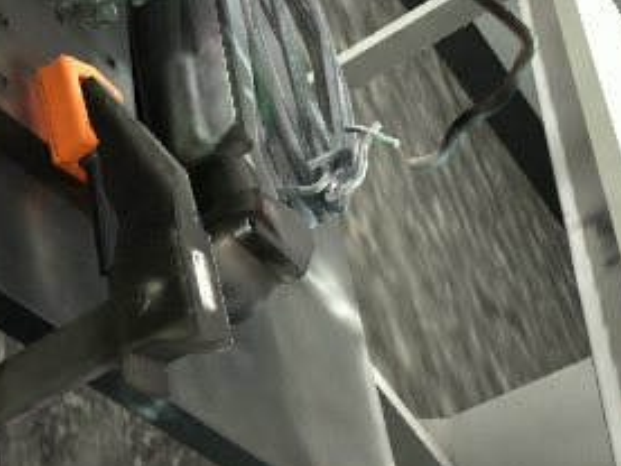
<question>Estimate the camera's range to point 373,411. Tell me briefly.</question>
<answer>The z-distance from the camera to point 373,411 is 0.547 meters.</answer>
<question>Estimate the camera's range to point 126,79. Tell me briefly.</question>
<answer>The z-distance from the camera to point 126,79 is 0.452 meters.</answer>
<question>Estimate the camera's range to point 16,14. Tell me briefly.</question>
<answer>The z-distance from the camera to point 16,14 is 0.407 meters.</answer>
<question>Estimate the camera's range to point 117,77. Tell me briefly.</question>
<answer>The z-distance from the camera to point 117,77 is 0.447 meters.</answer>
<question>Estimate the camera's range to point 34,59. Tell me briefly.</question>
<answer>The z-distance from the camera to point 34,59 is 0.403 meters.</answer>
